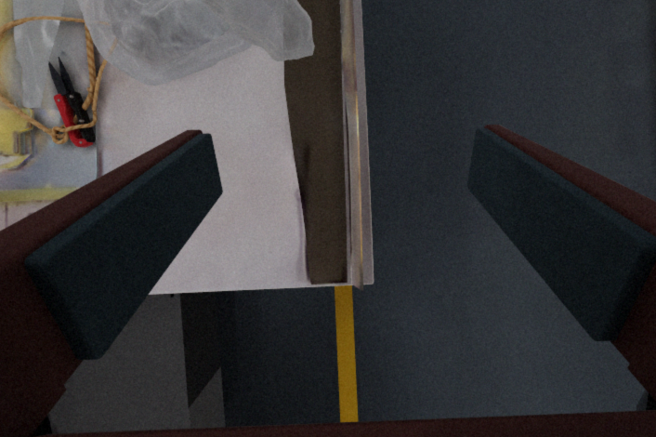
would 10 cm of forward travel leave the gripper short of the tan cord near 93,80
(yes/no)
yes
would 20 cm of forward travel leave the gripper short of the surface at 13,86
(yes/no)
yes
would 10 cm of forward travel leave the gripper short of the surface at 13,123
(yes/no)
yes
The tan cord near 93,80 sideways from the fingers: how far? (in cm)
26.5 cm left
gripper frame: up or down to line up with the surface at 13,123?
down
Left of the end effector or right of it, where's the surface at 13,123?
left
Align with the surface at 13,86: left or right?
left
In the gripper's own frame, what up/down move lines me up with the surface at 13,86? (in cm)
1.4 cm down
